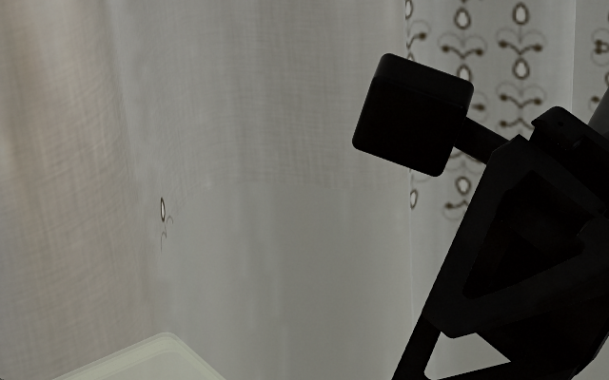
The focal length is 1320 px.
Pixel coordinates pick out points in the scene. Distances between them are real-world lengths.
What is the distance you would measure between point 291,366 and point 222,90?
0.213 m

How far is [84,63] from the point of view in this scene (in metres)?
0.607

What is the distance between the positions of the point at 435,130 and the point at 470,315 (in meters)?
0.119

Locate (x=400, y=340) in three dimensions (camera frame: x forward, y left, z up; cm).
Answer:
(89.2, -6.5, -10.2)

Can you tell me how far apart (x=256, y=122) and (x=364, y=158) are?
72 mm

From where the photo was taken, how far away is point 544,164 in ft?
1.621

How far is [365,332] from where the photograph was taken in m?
0.885

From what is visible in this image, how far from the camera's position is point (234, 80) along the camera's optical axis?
816mm

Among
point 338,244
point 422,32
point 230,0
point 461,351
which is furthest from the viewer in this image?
point 461,351

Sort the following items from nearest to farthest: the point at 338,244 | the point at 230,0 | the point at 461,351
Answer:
the point at 230,0 → the point at 338,244 → the point at 461,351

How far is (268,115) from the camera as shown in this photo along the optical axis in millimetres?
824

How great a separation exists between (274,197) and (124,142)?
21.0 cm

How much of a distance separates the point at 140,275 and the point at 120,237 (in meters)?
0.036

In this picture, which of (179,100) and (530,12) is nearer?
(179,100)

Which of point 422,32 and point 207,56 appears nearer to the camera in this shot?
point 207,56

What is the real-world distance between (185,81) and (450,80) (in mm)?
281

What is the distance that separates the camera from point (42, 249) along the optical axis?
61.9 cm

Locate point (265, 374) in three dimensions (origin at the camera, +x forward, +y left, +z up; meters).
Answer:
(0.926, 0.028, -0.130)

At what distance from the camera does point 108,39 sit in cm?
62.8

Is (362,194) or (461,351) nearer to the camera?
(362,194)

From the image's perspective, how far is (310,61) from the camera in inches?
31.36

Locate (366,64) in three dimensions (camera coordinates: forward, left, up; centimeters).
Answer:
(78.9, -3.7, 7.5)

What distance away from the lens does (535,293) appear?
1.523ft
